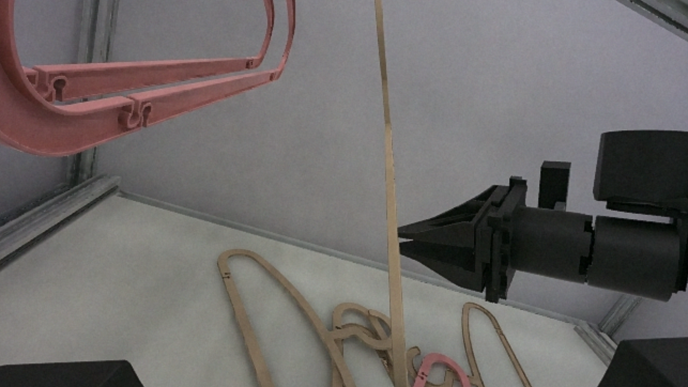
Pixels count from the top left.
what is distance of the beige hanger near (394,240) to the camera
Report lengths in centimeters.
It's roughly 15.4cm from the lens.

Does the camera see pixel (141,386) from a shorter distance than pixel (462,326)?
yes

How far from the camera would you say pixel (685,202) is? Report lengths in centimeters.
The camera is 20.0cm from pixel (685,202).

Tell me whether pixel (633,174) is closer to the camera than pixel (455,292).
yes

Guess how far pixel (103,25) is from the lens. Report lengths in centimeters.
Looks like 52.2cm.

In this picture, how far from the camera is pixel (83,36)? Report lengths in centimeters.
I'd say 52.7cm.

